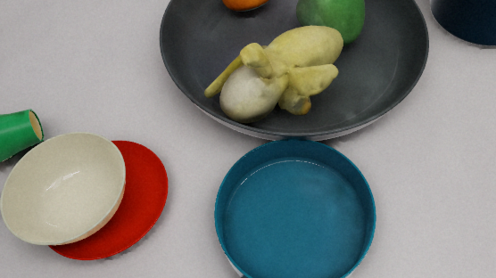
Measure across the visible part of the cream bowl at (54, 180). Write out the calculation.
Actual span ≈ 8.4 cm
Edge pixels: (2, 188), (124, 188)
Apparent span = 124 - 2 = 122 px
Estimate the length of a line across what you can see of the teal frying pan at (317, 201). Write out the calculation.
Actual span ≈ 11.5 cm
Edge pixels: (214, 218), (376, 218)
Apparent span = 376 - 214 = 162 px
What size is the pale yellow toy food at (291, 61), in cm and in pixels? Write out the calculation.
Actual span ≈ 11.0 cm
Edge pixels: (238, 121), (324, 26)
Apparent span = √((324 - 238)² + (121 - 26)²) = 128 px
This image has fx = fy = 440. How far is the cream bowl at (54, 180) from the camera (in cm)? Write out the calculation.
Distance = focal length · actual span / apparent span = 440 · 8.4 / 122 = 30.3 cm
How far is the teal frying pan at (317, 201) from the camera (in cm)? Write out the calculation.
Distance = focal length · actual span / apparent span = 440 · 11.5 / 162 = 31.2 cm
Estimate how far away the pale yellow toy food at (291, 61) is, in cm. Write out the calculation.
Distance = focal length · actual span / apparent span = 440 · 11.0 / 128 = 37.8 cm
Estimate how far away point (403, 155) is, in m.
0.366
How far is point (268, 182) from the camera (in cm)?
34.5
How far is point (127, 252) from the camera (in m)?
0.312
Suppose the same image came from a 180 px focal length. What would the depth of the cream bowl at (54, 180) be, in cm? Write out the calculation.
Distance = focal length · actual span / apparent span = 180 · 8.4 / 122 = 12.4 cm
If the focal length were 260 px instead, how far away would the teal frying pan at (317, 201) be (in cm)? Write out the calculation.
Distance = focal length · actual span / apparent span = 260 · 11.5 / 162 = 18.5 cm
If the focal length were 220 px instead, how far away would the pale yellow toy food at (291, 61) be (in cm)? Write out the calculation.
Distance = focal length · actual span / apparent span = 220 · 11.0 / 128 = 18.9 cm
